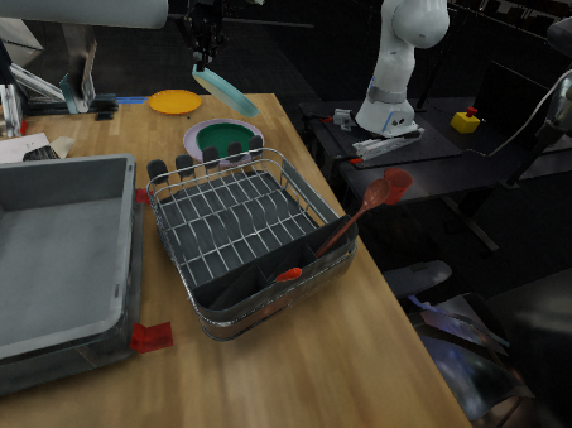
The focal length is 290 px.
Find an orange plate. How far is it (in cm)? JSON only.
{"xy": [167, 97], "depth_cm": 107.3}
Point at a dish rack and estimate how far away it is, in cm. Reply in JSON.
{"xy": [268, 214], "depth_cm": 69.5}
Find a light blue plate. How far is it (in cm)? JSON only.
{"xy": [216, 87], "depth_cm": 63.8}
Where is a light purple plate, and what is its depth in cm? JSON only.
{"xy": [192, 152], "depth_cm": 86.7}
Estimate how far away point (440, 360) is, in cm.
70.3
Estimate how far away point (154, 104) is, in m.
1.029
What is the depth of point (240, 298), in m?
0.503
